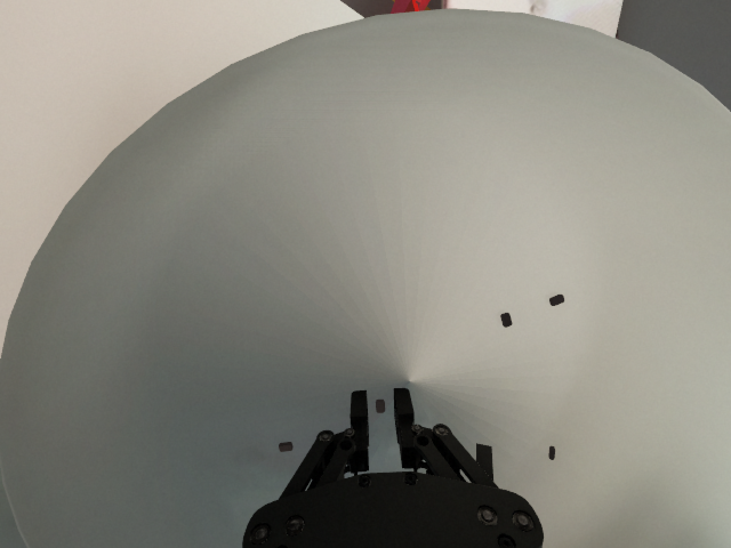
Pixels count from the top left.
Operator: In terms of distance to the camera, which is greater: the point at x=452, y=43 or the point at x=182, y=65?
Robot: point at x=182, y=65
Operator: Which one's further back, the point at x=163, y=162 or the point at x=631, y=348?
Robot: point at x=631, y=348
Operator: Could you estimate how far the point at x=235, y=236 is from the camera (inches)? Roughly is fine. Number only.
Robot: 6
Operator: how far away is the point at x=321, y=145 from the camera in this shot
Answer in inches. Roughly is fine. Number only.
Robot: 6
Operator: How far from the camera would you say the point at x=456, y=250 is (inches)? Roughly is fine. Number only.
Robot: 6
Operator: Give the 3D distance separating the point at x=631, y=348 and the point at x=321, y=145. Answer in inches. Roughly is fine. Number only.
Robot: 8
